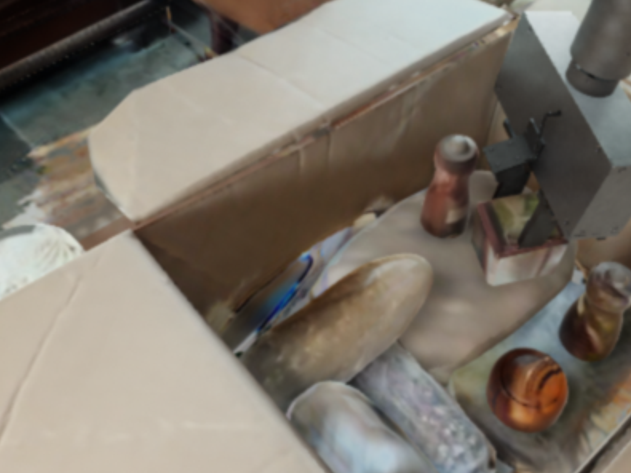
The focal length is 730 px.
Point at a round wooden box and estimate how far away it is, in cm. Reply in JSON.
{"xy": [532, 387], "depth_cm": 61.7}
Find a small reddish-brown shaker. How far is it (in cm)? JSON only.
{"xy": [446, 213], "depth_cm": 70.7}
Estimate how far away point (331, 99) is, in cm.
62.2
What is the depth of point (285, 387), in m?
0.56
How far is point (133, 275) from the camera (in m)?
0.48
